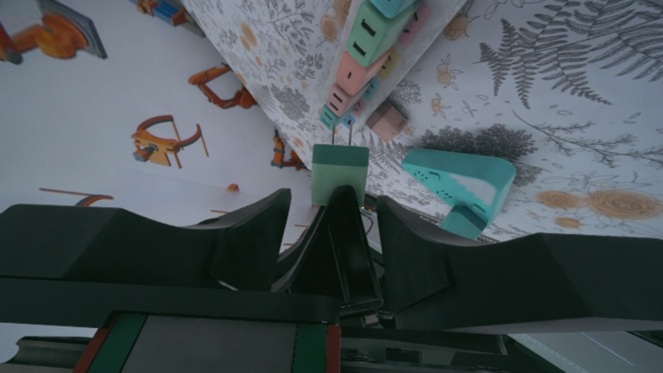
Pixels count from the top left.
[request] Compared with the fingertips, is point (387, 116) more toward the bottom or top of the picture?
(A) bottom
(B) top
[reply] B
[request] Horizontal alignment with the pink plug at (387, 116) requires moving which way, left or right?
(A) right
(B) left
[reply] A
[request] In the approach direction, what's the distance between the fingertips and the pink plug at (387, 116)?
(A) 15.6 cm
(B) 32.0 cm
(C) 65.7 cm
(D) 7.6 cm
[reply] A
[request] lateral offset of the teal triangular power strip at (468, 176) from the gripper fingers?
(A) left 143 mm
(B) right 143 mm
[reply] B
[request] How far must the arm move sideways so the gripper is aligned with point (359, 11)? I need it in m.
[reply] Right 0.012 m
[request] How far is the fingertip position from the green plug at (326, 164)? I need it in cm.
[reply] 1.9 cm
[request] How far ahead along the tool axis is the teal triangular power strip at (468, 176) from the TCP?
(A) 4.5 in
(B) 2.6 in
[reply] B
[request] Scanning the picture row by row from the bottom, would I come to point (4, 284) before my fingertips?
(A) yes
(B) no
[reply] A
